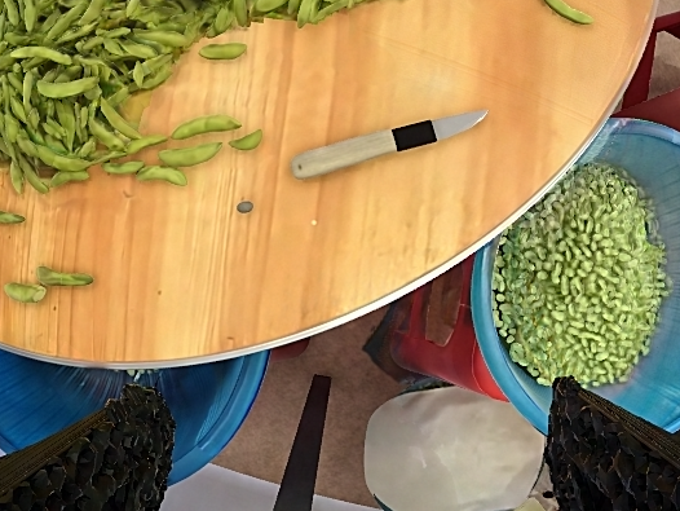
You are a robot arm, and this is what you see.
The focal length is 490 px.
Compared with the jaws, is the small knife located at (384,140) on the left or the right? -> right
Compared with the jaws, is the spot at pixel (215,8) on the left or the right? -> left
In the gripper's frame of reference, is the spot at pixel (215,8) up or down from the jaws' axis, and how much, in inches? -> It's 4.0 inches up.
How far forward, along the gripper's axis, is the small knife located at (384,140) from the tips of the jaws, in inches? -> 11.1 inches forward.
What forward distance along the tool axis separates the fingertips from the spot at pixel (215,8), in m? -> Something like 0.323 meters.
